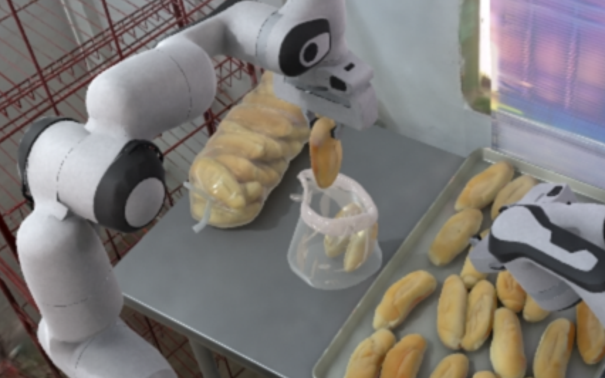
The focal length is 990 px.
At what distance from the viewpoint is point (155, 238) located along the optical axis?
2.11 m

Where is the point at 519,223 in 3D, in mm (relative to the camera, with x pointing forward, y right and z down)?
(1416, 313, 50)

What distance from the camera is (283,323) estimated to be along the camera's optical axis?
1.91 m

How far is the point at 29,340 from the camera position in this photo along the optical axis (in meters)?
3.14

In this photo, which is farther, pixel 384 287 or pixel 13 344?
pixel 13 344

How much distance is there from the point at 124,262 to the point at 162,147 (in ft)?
3.60

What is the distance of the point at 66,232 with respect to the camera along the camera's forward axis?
49.82 inches

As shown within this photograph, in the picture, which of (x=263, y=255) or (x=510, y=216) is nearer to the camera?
(x=510, y=216)

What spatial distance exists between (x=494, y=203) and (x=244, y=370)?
1209 millimetres

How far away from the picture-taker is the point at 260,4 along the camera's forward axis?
5.042 feet

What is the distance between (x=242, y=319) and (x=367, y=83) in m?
0.58

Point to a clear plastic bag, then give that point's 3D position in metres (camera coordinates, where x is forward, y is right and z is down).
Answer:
(328, 257), at (1.875, 0.050, 0.131)

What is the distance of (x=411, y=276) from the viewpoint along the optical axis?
187.8 cm

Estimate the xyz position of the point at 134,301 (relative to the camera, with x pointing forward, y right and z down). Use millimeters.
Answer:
(2008, -338, 227)

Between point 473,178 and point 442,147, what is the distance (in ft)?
0.96

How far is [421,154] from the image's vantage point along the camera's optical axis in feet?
7.10

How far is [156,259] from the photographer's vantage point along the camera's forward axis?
2.07m

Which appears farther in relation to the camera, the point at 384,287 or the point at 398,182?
the point at 398,182
